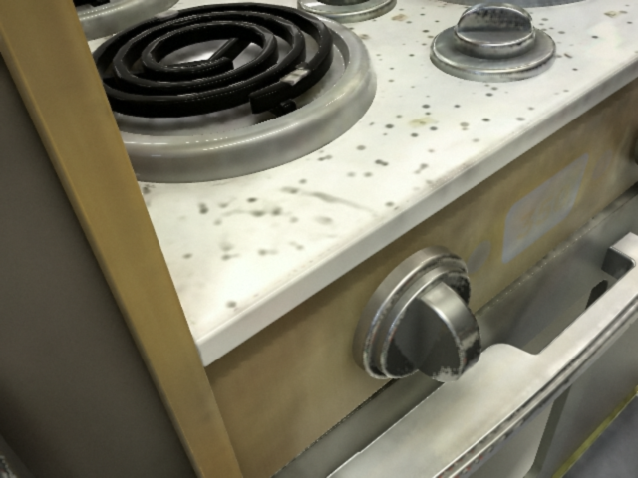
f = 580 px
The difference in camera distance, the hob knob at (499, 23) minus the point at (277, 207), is 5.6 cm.
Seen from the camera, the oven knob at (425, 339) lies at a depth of 20.8 cm.
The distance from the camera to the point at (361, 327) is 20.0 cm.
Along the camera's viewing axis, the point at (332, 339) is 20.1 cm out.
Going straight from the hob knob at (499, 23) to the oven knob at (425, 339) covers 13.6 cm.
